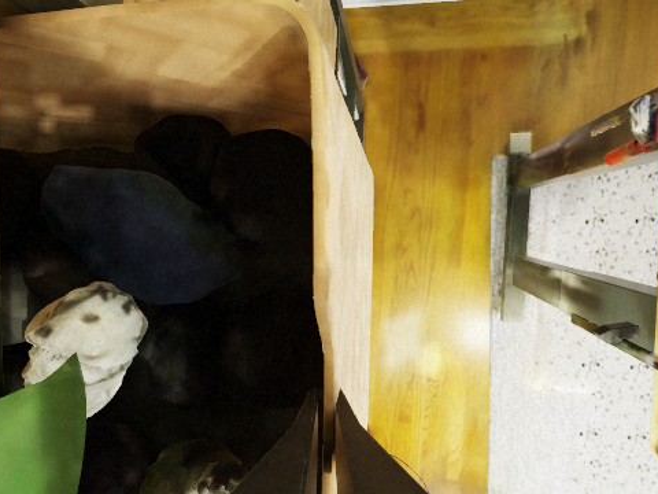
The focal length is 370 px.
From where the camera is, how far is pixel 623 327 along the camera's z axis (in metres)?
0.556

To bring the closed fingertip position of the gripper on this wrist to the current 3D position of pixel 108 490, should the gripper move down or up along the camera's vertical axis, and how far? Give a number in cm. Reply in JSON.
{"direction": "down", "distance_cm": 9.2}

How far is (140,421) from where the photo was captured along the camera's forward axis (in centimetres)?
28.8

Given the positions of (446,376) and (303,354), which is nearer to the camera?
(303,354)

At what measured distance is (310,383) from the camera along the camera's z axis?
19.6cm

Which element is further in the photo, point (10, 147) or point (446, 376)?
point (446, 376)

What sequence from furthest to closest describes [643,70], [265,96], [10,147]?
[643,70]
[10,147]
[265,96]

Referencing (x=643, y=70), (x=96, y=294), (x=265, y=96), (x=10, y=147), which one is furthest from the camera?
(x=643, y=70)

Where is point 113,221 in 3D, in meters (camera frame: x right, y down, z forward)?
(-0.109, -0.013, 0.185)

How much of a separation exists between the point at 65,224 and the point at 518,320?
146.4cm

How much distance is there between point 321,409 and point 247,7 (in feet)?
0.789

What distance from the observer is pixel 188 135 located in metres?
0.211

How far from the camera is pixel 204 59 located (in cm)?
14.6

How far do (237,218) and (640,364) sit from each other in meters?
1.736

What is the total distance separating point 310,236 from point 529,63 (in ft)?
4.945

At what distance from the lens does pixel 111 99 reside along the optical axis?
195 millimetres

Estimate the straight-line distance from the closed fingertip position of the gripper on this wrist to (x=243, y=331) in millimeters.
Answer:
67

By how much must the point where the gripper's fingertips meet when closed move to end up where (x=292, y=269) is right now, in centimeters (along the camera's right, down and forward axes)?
(-2.5, -4.7, 10.7)

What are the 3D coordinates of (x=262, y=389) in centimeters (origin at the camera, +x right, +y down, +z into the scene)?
(-3.5, 7.4, 19.3)

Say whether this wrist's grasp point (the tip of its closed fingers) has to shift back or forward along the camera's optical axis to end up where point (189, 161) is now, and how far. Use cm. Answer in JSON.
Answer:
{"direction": "forward", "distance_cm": 6.1}

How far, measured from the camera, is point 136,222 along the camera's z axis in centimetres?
18.5

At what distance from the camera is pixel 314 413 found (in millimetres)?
129

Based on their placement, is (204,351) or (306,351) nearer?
(306,351)

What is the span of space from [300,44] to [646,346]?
80.1 cm

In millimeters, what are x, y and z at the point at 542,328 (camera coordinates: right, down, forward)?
(804, 309, 1428)

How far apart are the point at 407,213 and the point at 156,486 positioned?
136.6 centimetres

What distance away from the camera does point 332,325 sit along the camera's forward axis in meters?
0.122
